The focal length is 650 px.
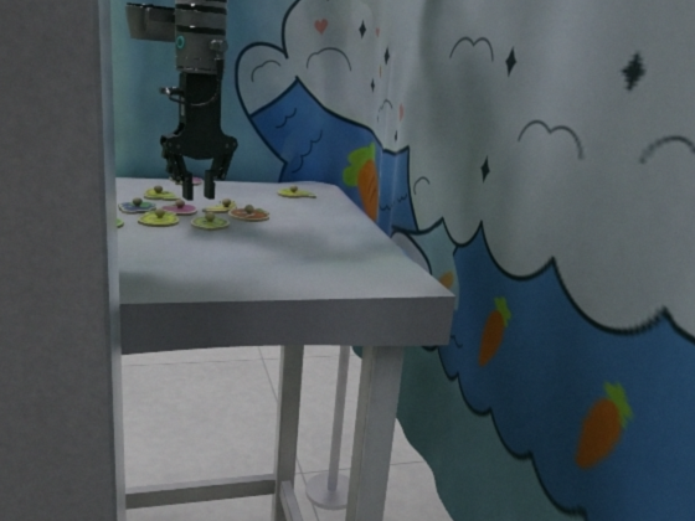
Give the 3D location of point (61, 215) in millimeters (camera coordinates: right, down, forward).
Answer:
(-148, -23, 337)

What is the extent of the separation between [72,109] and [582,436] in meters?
0.449

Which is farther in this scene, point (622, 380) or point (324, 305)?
point (324, 305)

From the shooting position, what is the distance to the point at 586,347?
20.95 inches

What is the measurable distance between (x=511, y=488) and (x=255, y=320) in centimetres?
31.0

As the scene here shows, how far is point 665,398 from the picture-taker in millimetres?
439

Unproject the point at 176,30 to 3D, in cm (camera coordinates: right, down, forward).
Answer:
(-18.9, -25.5, 72.5)

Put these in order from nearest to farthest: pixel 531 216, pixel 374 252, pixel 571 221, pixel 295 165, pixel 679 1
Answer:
pixel 679 1, pixel 571 221, pixel 531 216, pixel 374 252, pixel 295 165

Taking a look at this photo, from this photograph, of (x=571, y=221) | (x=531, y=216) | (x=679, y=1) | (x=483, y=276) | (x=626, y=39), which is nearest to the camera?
(x=679, y=1)

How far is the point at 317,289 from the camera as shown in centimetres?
64.0

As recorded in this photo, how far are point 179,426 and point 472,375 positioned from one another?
46.01 inches

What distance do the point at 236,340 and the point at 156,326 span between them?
0.073 metres

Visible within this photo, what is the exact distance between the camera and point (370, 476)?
740 millimetres

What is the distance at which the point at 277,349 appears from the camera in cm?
217.6

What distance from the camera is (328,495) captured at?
146.3 cm

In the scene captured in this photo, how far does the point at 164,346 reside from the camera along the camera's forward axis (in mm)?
588

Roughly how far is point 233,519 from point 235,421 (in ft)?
1.260

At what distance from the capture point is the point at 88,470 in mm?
387

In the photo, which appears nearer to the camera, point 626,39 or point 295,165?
point 626,39

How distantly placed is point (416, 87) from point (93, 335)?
1.963 feet

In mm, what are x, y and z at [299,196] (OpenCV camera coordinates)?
(-74, -99, 1019)

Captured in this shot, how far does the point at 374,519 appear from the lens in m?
0.762
